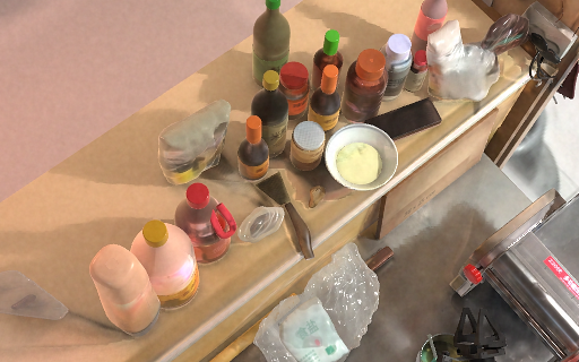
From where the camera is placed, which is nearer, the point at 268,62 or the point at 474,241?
the point at 268,62

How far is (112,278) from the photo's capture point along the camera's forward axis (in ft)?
4.644

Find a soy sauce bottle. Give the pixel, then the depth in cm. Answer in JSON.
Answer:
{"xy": [321, 104], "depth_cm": 180.9}

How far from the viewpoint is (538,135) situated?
3.180 metres

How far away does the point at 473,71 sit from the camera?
6.239 feet

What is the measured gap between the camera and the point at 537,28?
1961 millimetres

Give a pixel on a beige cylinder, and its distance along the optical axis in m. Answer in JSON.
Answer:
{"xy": [138, 302], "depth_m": 1.540}

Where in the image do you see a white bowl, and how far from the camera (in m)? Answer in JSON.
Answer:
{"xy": [360, 129], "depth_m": 1.856}

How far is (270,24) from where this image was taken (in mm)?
1743

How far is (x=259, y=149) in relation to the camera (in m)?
1.742

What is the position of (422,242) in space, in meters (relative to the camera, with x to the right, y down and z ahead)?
(0.350, 0.163, 2.141)

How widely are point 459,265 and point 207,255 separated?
2.430 feet

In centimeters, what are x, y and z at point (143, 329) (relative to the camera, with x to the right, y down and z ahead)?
(-29.8, 30.3, 165.4)

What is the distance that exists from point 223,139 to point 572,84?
3.229 feet

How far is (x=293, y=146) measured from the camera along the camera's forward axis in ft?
5.918

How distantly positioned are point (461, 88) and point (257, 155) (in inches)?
21.12

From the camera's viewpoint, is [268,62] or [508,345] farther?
[508,345]

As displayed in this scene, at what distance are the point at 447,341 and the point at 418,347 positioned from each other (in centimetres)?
7.2

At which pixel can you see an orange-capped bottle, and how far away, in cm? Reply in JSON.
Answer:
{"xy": [355, 103], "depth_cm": 184.9}

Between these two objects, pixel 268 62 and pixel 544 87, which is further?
pixel 544 87

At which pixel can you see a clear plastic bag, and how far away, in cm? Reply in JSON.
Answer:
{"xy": [347, 312], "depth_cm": 198.0}

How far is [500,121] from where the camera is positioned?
2283mm
